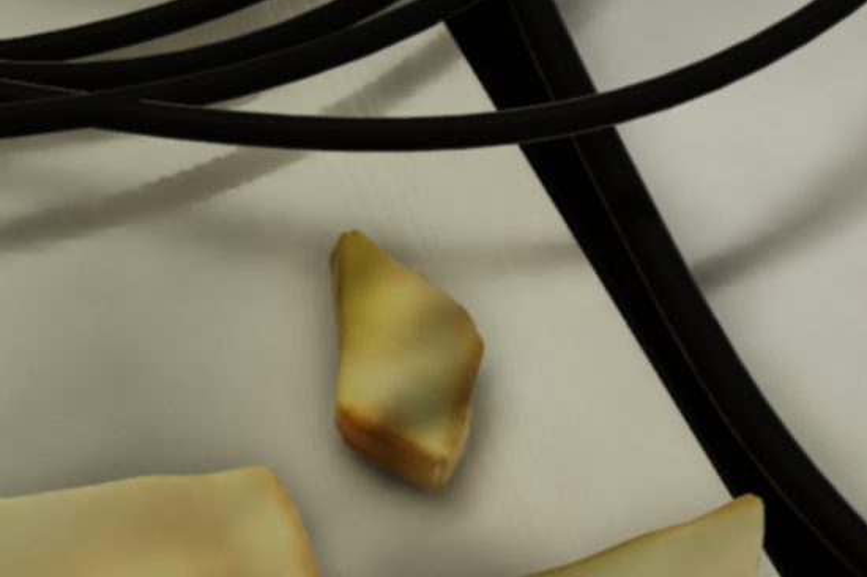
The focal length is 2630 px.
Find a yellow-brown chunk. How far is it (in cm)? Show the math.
Position in the image: (421, 328)
Edges: (405, 266), (412, 480)
Apparent size = √((412 − 405)² + (480 − 266)²) = 214 px
Actual size ≈ 3.2 cm
Depth = focal length × actual size ÷ apparent size = 2630 × 3.2 ÷ 214 = 39.3 cm
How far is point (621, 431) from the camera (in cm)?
40.1
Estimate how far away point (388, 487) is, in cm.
39.2
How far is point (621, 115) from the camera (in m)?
0.398
